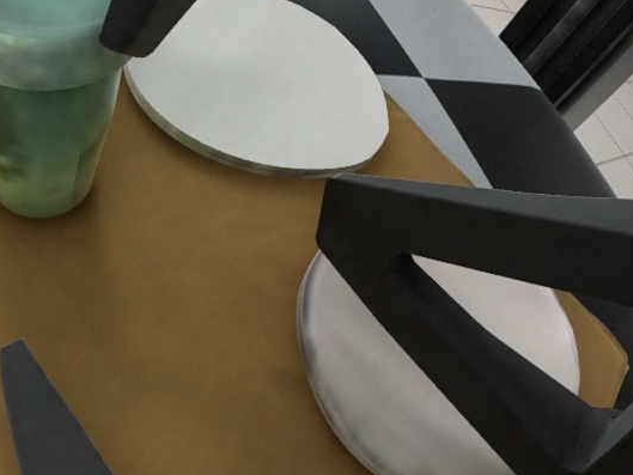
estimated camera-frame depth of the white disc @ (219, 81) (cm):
12.0
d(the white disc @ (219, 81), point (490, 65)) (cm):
13.9
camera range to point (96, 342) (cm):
8.3
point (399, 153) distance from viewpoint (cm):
14.0
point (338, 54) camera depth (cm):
14.6
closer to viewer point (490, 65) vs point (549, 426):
point (549, 426)
